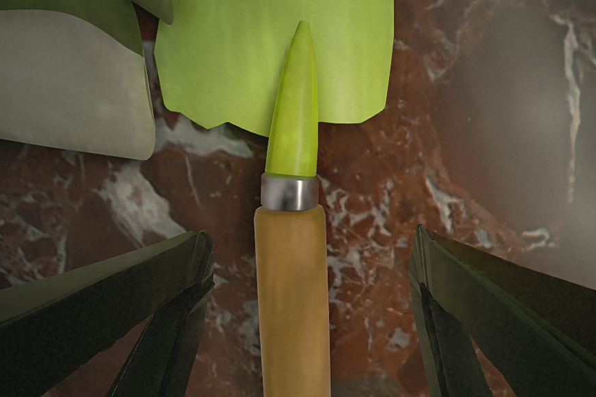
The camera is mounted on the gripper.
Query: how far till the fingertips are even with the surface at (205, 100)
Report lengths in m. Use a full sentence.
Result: The forward distance from the fingertips along the approach axis to the surface at (205, 100) is 0.038 metres.
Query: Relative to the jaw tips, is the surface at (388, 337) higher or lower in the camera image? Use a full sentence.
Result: In the camera image, the surface at (388, 337) appears lower than the jaw tips.
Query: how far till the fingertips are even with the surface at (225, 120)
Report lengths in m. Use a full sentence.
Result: The forward distance from the fingertips along the approach axis to the surface at (225, 120) is 0.035 metres.
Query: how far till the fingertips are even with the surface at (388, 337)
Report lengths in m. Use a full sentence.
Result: The forward distance from the fingertips along the approach axis to the surface at (388, 337) is 0.024 metres.
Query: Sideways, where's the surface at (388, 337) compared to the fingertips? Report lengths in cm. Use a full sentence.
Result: The side-to-side move that centers the gripper on the surface at (388, 337) is 2.5 centimetres right.
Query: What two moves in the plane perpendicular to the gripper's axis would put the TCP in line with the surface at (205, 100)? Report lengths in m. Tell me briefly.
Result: Move 0.034 metres left and 0.031 metres up.
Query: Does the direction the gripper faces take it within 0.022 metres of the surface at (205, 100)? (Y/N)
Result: N
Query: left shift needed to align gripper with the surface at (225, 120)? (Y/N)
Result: Y
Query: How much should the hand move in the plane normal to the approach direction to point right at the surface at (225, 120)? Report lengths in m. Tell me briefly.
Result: Shift 0.028 metres left and 0.025 metres up.
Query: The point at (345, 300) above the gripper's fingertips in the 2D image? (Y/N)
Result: N.
